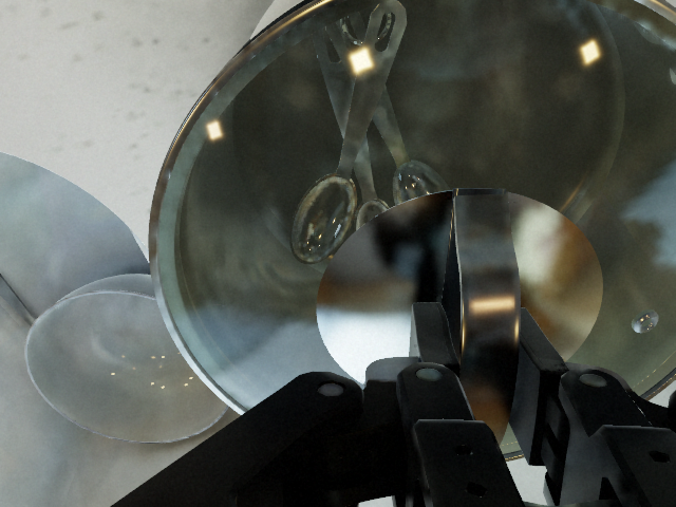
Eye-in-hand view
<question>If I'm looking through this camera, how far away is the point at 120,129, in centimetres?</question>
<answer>That's 29.1 cm.</answer>
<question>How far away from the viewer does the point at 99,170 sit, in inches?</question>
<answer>The camera is 11.9 in from the point at 99,170.</answer>
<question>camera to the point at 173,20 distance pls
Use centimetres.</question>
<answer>I'd estimate 26.5 cm.</answer>
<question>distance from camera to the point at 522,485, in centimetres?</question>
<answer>Depth: 42.0 cm.</answer>
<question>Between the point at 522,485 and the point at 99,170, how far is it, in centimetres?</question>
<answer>Best guess: 31.1 cm.</answer>
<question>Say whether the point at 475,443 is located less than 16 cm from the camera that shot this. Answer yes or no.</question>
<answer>Yes.</answer>
